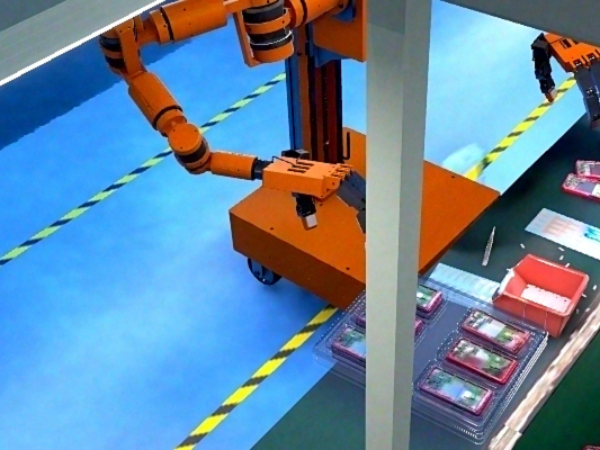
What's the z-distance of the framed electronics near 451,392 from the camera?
About 165 cm.
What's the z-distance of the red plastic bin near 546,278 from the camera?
About 187 cm.
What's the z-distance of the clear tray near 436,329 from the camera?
About 177 cm.
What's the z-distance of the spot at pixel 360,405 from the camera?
About 169 cm.
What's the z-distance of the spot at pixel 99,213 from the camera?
About 330 cm.
